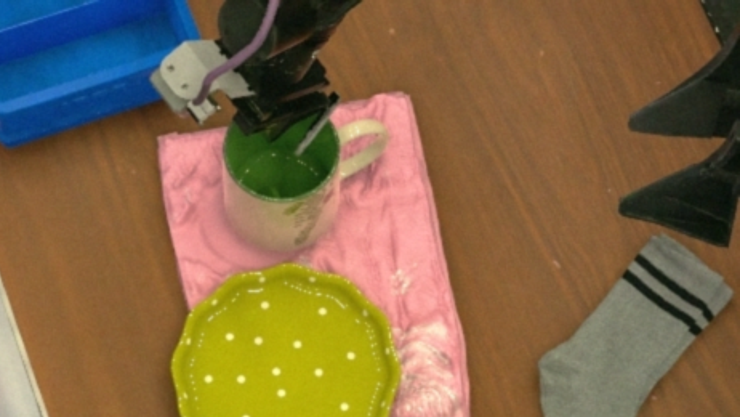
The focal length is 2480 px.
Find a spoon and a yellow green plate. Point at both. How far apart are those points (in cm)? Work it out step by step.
Spoon: pixel (297, 151), depth: about 217.1 cm
Yellow green plate: pixel (268, 382), depth: about 216.7 cm
Offset across the image: about 20.4 cm
Depth offset = 217.1 - 216.7 = 0.4 cm
Distance = sqrt(offset across the image^2 + depth offset^2) = sqrt(20.4^2 + 0.4^2) = 20.4 cm
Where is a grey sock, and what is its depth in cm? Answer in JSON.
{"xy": [607, 372], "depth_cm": 218.5}
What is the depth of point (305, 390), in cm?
216.5
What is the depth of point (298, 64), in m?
2.046
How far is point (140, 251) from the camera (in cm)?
222.9
